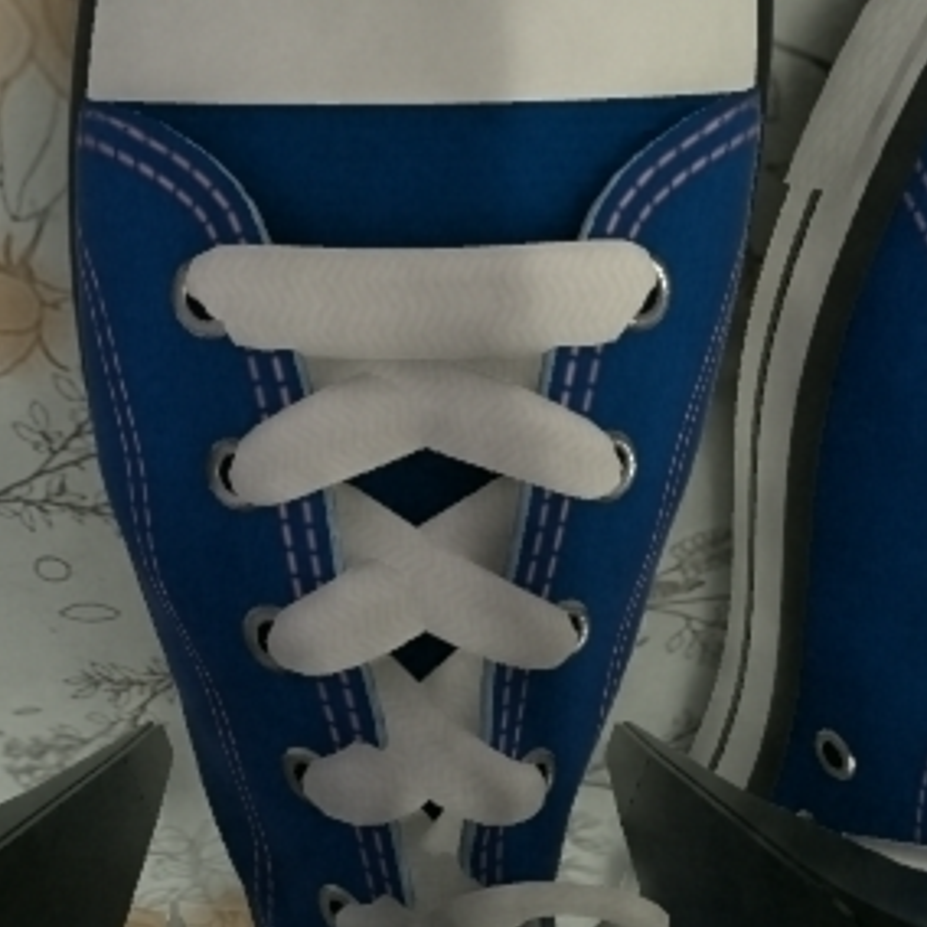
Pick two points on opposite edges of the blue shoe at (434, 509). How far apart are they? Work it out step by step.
Physical span ~ 6.8 cm
Edge pixels: (108, 501), (675, 515)
Apparent span = sqrt((675 - 108)**2 + (515 - 501)**2) = 567 px
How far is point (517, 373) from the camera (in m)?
0.077
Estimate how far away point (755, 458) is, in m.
0.120
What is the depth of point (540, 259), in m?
0.071
